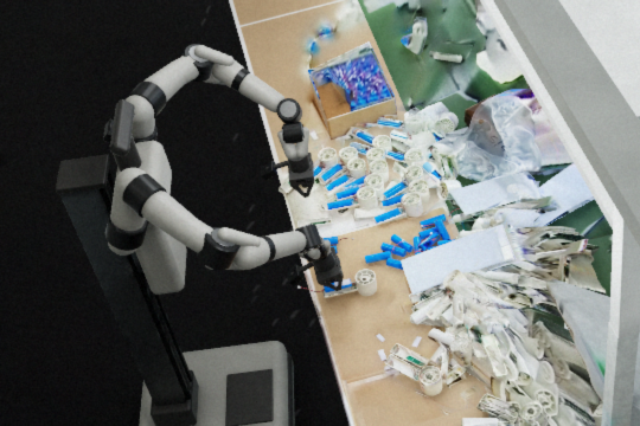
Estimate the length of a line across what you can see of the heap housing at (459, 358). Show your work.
Actual span ≈ 10.4 cm
Opposite edges: (457, 377), (462, 337)
Apparent span = sqrt((462 - 457)^2 + (377 - 337)^2) = 40 px
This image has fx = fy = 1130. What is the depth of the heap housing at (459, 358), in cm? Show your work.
Depth = focal length * actual span / apparent span = 1130 * 10.4 / 40 = 293.8 cm
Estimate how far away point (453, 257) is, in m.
3.022
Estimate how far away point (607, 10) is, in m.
2.610
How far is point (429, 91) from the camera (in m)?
3.660
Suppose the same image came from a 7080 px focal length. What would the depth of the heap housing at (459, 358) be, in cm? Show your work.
Depth = focal length * actual span / apparent span = 7080 * 10.4 / 40 = 1840.8 cm
